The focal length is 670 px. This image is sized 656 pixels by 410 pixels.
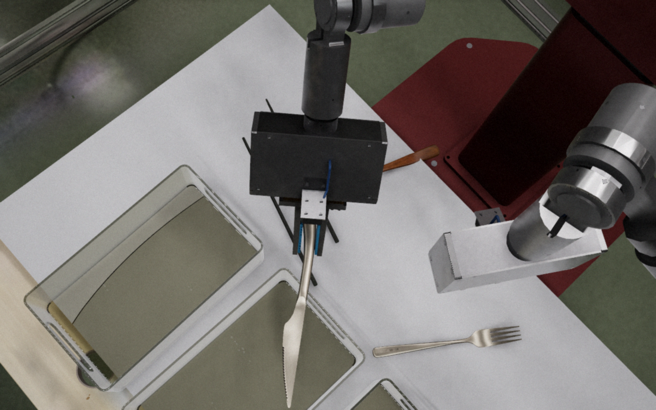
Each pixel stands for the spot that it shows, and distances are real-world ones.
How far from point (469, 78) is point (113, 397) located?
3.015 feet

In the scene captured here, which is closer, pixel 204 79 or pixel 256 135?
pixel 256 135

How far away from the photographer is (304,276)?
31.65 inches

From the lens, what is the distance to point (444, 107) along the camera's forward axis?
135.3cm

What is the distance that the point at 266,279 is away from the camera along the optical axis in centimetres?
90.6

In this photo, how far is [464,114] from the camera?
135.2 cm

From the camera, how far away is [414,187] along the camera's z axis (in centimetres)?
95.5

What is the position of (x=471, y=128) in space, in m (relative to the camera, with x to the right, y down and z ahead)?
(0.288, -0.154, 1.345)

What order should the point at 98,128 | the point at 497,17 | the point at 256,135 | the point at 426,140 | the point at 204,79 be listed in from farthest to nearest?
the point at 497,17 → the point at 98,128 → the point at 426,140 → the point at 204,79 → the point at 256,135

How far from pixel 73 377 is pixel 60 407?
1.53 inches

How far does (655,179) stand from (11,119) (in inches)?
58.61

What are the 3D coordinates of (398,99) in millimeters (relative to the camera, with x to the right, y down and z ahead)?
(142, -213, 1350)

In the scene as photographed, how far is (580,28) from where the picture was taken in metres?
0.813

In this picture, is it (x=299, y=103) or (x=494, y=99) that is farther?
(x=494, y=99)

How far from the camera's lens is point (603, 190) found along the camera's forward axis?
0.450 meters

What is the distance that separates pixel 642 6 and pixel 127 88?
1.243 meters

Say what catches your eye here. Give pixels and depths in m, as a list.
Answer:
- silver knife (290, 328): 0.789 m
- smoky plastic basket (150, 260): 0.898 m
- brown wooden spoon (426, 154): 0.969 m
- silver fork (483, 341): 0.902 m

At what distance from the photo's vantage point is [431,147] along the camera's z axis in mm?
972
